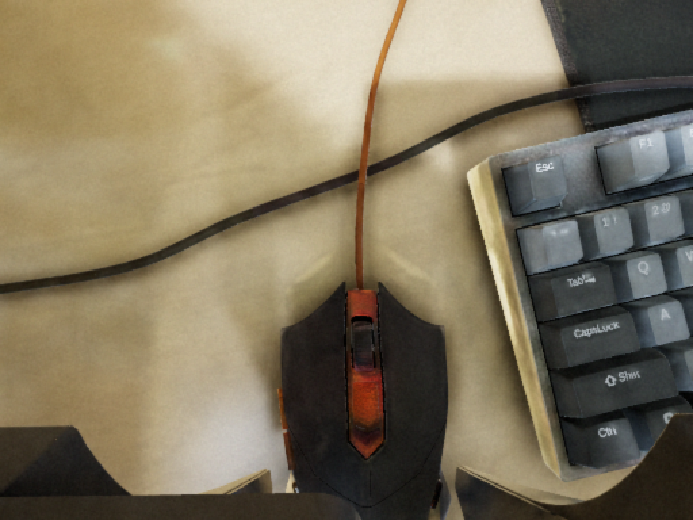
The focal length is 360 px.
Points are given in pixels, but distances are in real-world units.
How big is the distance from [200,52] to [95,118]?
60mm

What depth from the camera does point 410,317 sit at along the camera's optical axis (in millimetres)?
148

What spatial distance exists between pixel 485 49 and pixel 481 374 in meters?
0.155

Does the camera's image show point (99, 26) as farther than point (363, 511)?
Yes

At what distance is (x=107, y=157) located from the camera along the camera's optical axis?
0.172 m

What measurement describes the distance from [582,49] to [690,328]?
5.21 inches

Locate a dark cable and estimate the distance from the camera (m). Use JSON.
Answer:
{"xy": [307, 194], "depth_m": 0.165}

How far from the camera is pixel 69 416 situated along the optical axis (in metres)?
0.163

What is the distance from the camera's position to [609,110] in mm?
170

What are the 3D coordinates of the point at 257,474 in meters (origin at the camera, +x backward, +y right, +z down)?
(-0.130, -0.032, 0.077)

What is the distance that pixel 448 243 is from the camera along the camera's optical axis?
0.554 feet

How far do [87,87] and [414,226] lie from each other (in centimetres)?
17.1

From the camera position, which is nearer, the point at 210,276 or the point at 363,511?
the point at 363,511

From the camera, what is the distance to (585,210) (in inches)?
5.60

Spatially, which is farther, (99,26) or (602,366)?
(99,26)

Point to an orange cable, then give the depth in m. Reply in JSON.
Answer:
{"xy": [389, 41], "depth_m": 0.173}

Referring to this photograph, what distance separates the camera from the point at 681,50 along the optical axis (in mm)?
172

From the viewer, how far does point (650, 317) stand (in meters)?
0.133

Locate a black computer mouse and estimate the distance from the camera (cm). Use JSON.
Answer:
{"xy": [352, 387], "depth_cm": 13.5}

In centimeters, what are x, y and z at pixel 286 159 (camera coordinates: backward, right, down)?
(-17.2, -2.9, -4.8)
